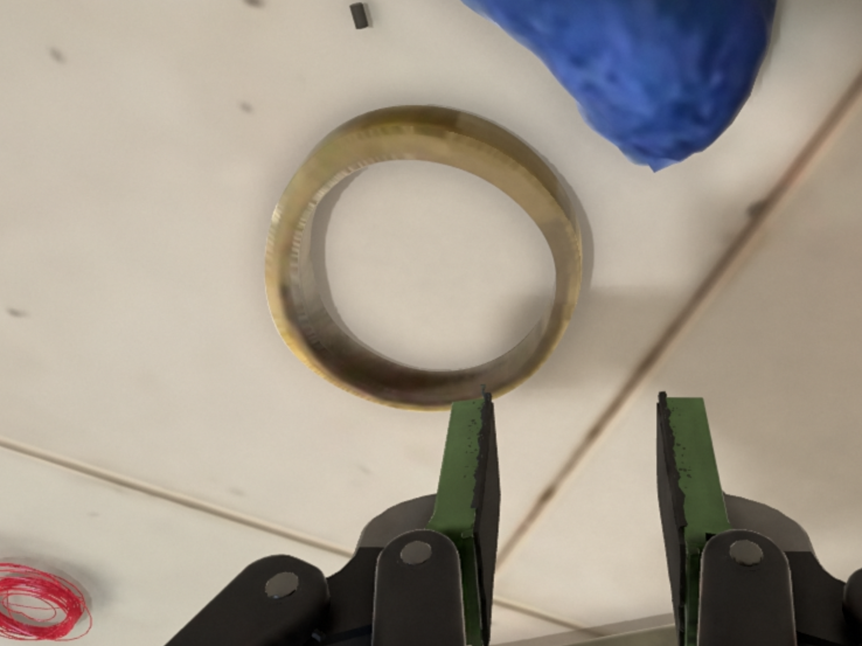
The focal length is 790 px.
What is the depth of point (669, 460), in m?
0.13
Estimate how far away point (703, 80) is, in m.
0.14
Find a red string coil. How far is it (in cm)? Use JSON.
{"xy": [25, 630], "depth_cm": 31.9}
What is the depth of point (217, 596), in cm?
10.7
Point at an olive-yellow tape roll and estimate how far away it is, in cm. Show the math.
Location: (312, 327)
Endpoints: (283, 189), (565, 330)
Apparent size = √((565 - 283)² + (330 - 189)²) = 315 px
True size ≈ 8.0 cm
Distance from the camera = focal length · true size / apparent size = 790 · 8.0 / 315 = 20.1 cm
